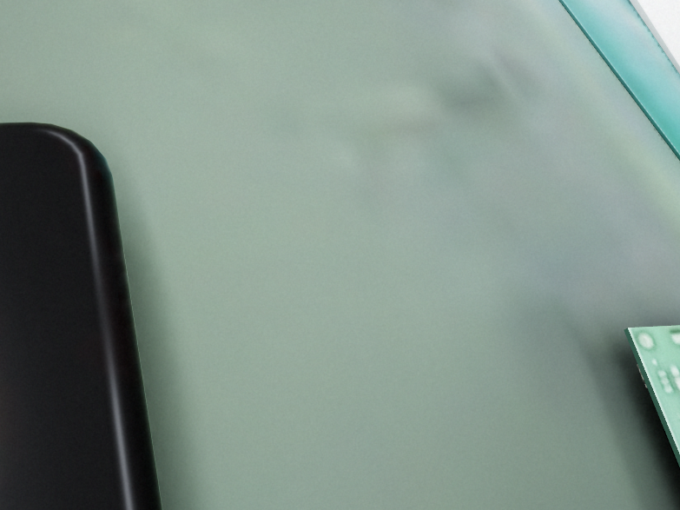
Between the surface at (107, 497) and the surface at (348, 412), which is nearer the lens?
1. the surface at (348, 412)
2. the surface at (107, 497)
2.
From where this photo was taken, how far away is the surface at (612, 125)?
1. 901 mm
2. 457 mm
3. 231 mm
3.
Do you think the surface at (536, 314) or the surface at (472, 2) is closer to the camera?
1. the surface at (536, 314)
2. the surface at (472, 2)
1.
Can you tell me whether the surface at (526, 74) or the surface at (342, 321) is closer to the camera?
1. the surface at (526, 74)
2. the surface at (342, 321)
2.
How far from the surface at (612, 125) is the surface at (472, 2)?
1. 140 mm
2. 495 mm
3. 74 mm
4. 263 mm
3.
How far apart, point to point, are the surface at (526, 74) and the surface at (536, 314)?
1. 24 mm
2. 218 mm
3. 50 mm
4. 104 mm
4.
